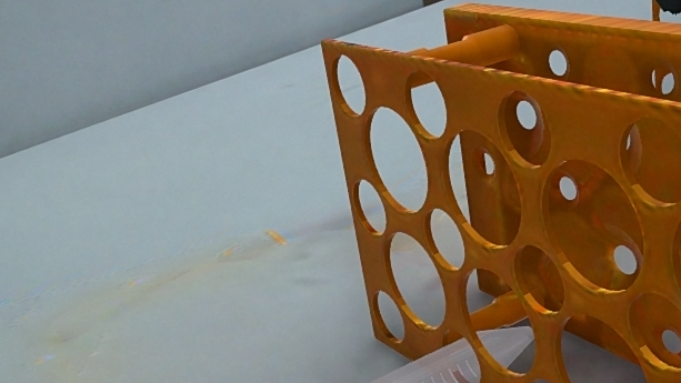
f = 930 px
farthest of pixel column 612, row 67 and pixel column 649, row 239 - Pixel column 612, row 67.
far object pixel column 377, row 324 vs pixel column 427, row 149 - Pixel column 377, row 324.
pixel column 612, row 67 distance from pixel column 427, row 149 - 53 millimeters.
